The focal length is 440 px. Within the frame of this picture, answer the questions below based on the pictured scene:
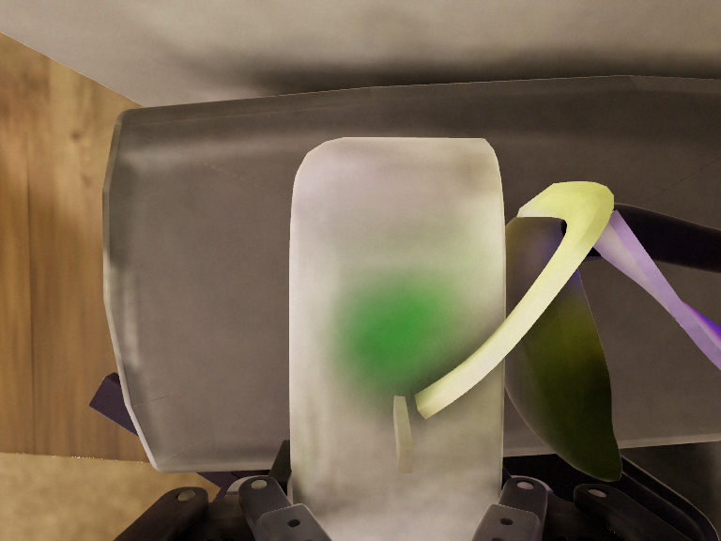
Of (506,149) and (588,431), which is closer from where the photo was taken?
(588,431)

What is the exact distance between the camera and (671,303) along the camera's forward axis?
0.336 ft

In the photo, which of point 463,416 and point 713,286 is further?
point 713,286

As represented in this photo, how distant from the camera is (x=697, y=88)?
0.804 feet

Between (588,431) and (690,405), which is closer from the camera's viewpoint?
(588,431)

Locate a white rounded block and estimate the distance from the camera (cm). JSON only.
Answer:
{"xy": [406, 395], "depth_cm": 13.2}

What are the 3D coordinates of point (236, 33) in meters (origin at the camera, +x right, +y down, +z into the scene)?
(-0.071, -0.134, 0.251)

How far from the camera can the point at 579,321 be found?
0.389 ft

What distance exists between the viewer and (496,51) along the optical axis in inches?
10.17

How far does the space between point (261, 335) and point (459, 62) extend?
209 millimetres

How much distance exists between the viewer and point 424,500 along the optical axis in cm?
13.5

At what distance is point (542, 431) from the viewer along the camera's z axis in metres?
0.124

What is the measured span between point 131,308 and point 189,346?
41mm

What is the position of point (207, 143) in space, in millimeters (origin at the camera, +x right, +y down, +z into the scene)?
(-87, -72, 252)

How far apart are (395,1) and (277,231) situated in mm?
131

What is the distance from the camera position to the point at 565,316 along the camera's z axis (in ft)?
0.396

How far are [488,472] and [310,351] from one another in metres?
0.065

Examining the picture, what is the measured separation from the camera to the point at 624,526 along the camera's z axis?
109 millimetres
